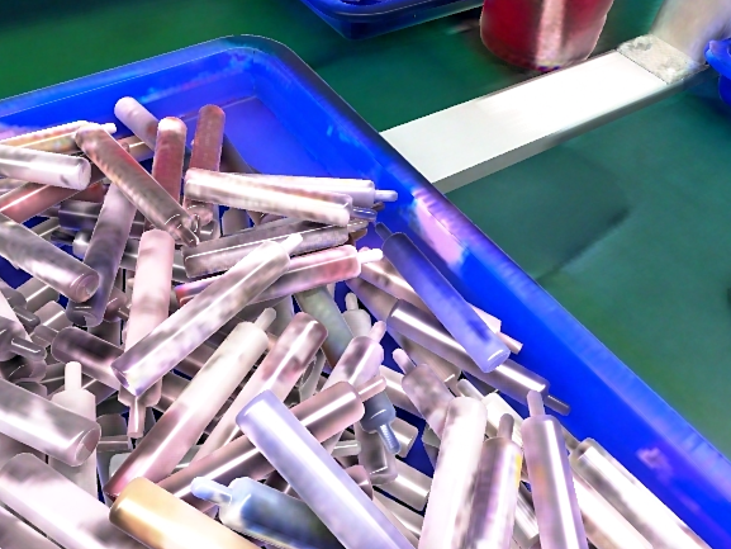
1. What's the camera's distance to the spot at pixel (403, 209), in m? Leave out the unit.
0.241
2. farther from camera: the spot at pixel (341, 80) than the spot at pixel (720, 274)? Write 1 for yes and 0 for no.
1
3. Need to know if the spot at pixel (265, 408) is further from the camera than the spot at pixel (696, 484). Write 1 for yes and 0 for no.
0
